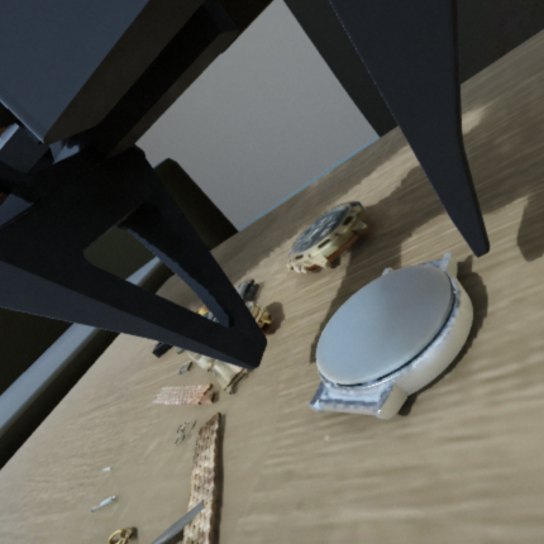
Input: Which is more close to camera, the surface at <17, 60> or the silver round watch case located at <363, 343>?
a. the silver round watch case located at <363, 343>
b. the surface at <17, 60>
Output: b. the surface at <17, 60>
Input: Given the surface at <75, 246> and the surface at <491, 415>, return the one closer to the camera.
a. the surface at <491, 415>
b. the surface at <75, 246>
Output: a. the surface at <491, 415>
Input: depth from camera for the surface at <456, 329>
a. 93 mm
b. 194 mm
c. 134 mm
d. 64 mm
Output: a. 93 mm
Input: Please give distance of the surface at <456, 329> from the silver round watch case located at <363, 343>.
Output: 25 mm
Input: Estimate the camera's range to the surface at <166, 424>.
a. 103 mm
b. 188 mm
c. 57 mm
Output: b. 188 mm
Input: The surface at <392, 44> nearer to the lens than the surface at <17, 349>?
a. Yes
b. No
Output: a. Yes
Input: need distance the surface at <166, 424> to the surface at <491, 415>
a. 80 mm
b. 290 mm
c. 152 mm
d. 42 mm
Output: c. 152 mm
